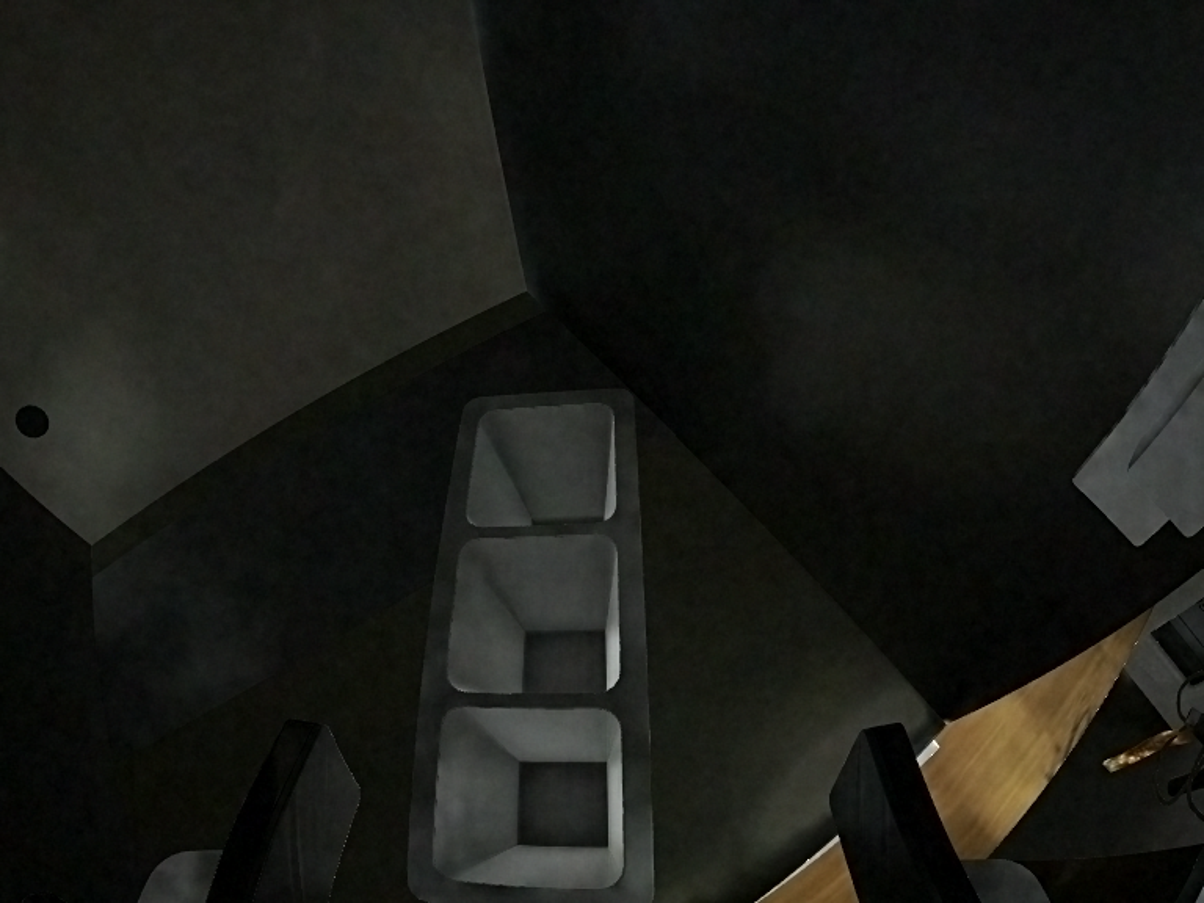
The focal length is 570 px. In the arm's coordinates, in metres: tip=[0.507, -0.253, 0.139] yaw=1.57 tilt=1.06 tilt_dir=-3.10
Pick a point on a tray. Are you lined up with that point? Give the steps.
Tray: at (533, 522)
Going straight down, the gripper lands at: (614, 756)
Gap right in the picture ≈ -0.030 m
Gap up in the picture ≈ 0.085 m
Picture right, in the arm's axes = (cos(yaw), sin(yaw)) = (cos(1.57), sin(1.57)) = (0.001, 1.000)
Picture up, in the arm's axes = (-sin(yaw), cos(yaw)) = (-1.000, 0.001)
Move = gap right × picture right + gap up × picture up = -0.030 × (0.001, 1.000) + 0.085 × (-1.000, 0.001) = (-0.085, -0.030) m
Goal = tip + move = (0.507, -0.253) + (-0.085, -0.030) = (0.422, -0.283) m
Distance to move = √((-0.085)² + (-0.030)²) = 0.090 m
Lined up (within 0.02 m)? 0.090 ≥ 0.02, so no
